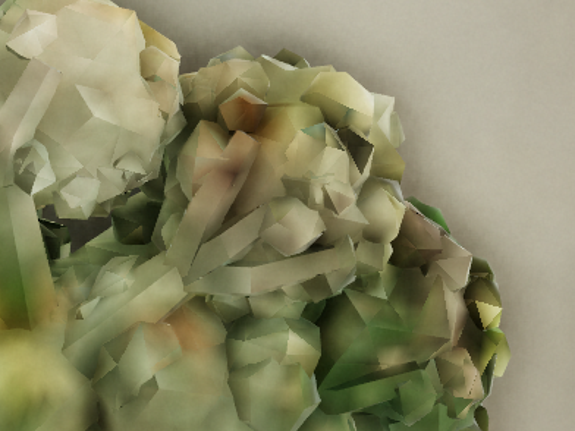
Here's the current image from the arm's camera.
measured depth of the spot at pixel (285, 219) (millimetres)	87
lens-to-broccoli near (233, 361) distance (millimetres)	92
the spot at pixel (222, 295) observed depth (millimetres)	91
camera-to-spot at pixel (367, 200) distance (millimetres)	90
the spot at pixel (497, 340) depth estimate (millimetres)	104
